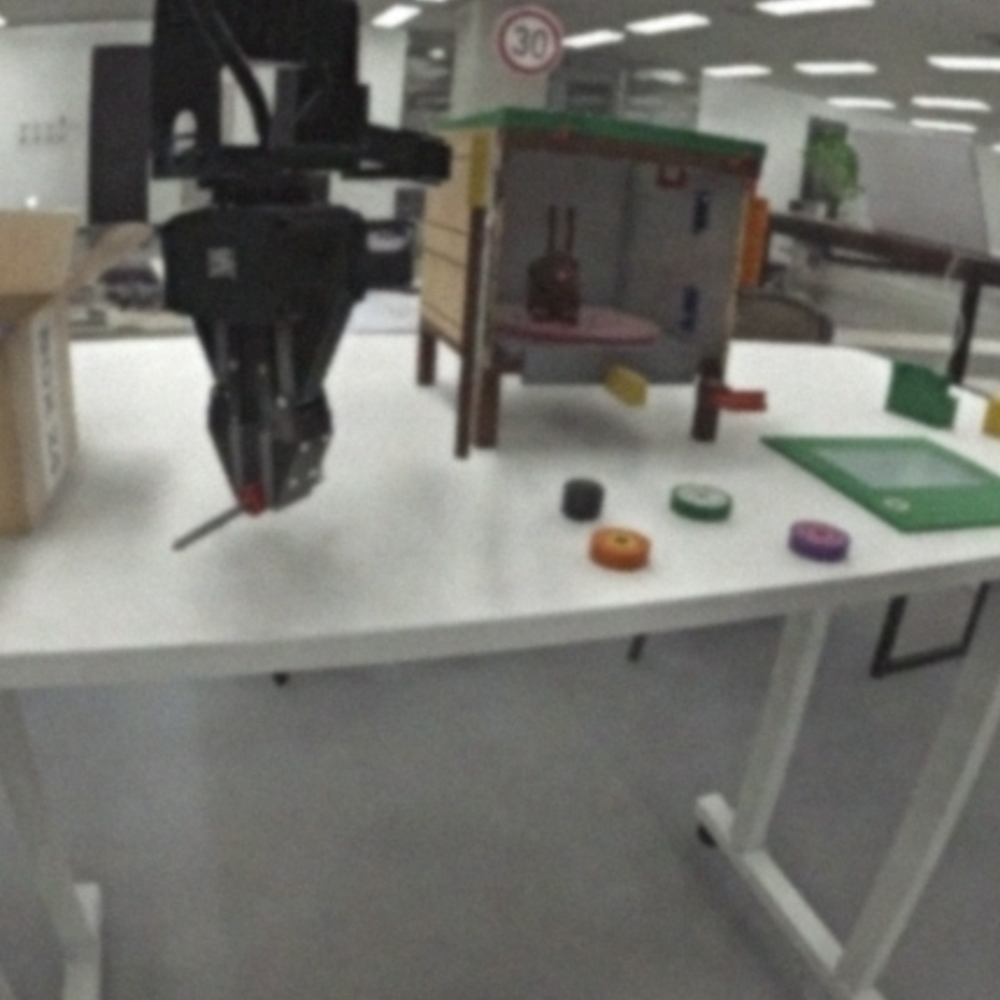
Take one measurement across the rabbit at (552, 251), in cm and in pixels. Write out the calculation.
Actual size ~ 8.4 cm
Edge pixels: (552, 204), (552, 320)
Size in pixels = 320 - 204 = 116 px
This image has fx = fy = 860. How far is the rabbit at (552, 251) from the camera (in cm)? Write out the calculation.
Distance = focal length * actual size / size in pixels = 860 * 8.4 / 116 = 62.3 cm
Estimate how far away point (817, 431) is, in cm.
68.5
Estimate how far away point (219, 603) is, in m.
0.35
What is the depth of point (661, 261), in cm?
66.8
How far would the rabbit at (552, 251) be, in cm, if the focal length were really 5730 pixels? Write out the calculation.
Distance = focal length * actual size / size in pixels = 5730 * 8.4 / 116 = 414.9 cm
